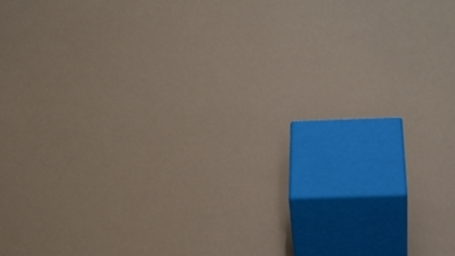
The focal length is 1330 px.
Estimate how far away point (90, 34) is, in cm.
73.7
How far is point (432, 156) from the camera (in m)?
0.648
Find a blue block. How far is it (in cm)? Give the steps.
Pixel: (355, 222)
Edge pixels: (288, 198), (407, 195)
Apparent span = √((407 − 288)² + (198 − 195)²) = 119 px
Actual span ≈ 5.0 cm
Distance from the camera = focal length × actual span ÷ apparent span = 1330 × 5.0 ÷ 119 = 55.9 cm
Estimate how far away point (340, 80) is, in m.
0.694
